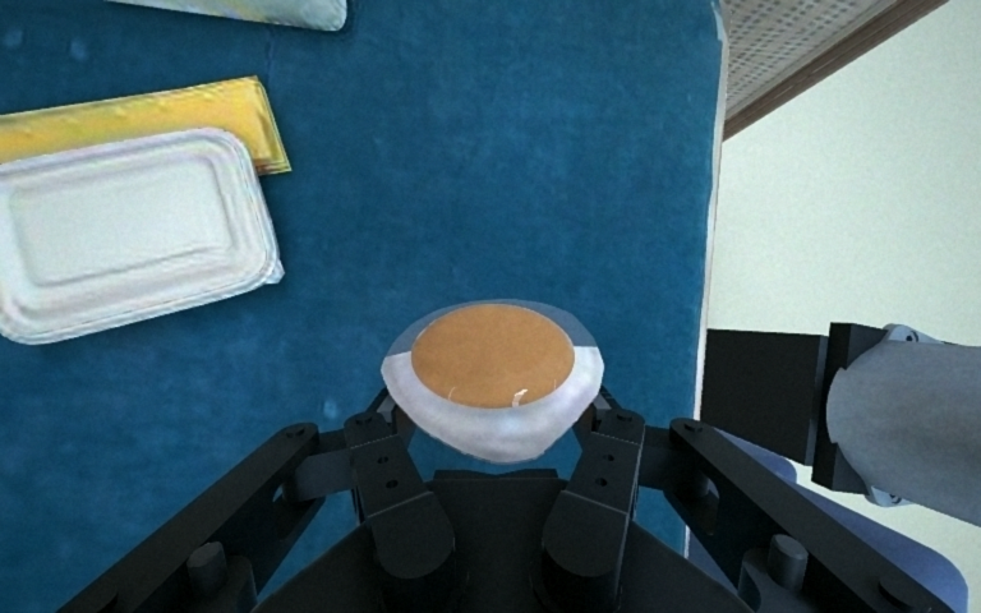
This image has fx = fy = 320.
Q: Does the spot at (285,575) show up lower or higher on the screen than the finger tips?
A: The spot at (285,575) is lower in the frame.
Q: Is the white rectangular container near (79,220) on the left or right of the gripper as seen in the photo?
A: I'm going with left.
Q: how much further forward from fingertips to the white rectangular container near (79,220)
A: The white rectangular container near (79,220) is 10.1 cm ahead.
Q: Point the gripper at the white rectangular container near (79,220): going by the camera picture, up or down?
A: It has to go up to point at the white rectangular container near (79,220).
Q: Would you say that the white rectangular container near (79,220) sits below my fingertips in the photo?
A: No.
